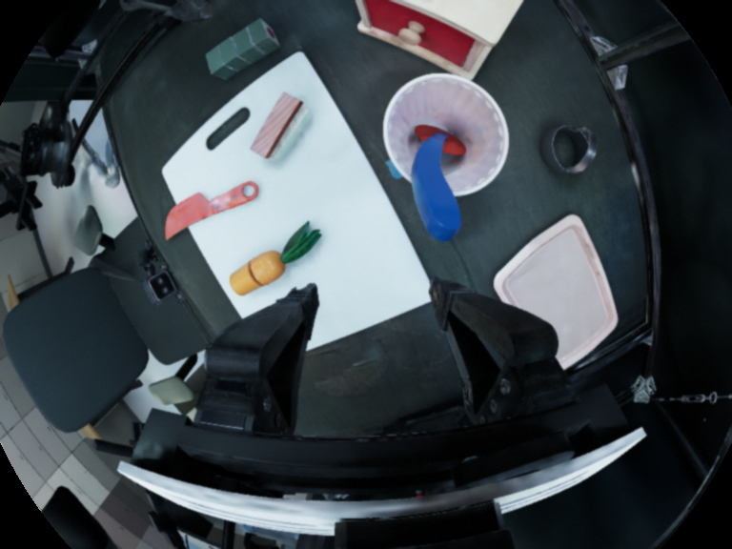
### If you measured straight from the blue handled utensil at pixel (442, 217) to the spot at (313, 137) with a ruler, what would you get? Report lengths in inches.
8.3 inches

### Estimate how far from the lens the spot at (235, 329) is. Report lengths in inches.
3.4 inches

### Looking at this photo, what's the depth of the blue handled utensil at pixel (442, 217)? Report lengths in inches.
6.5 inches

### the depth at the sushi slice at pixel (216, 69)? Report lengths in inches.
9.6 inches

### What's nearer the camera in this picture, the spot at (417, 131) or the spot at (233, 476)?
the spot at (233, 476)

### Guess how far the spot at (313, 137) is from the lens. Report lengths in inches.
11.6 inches

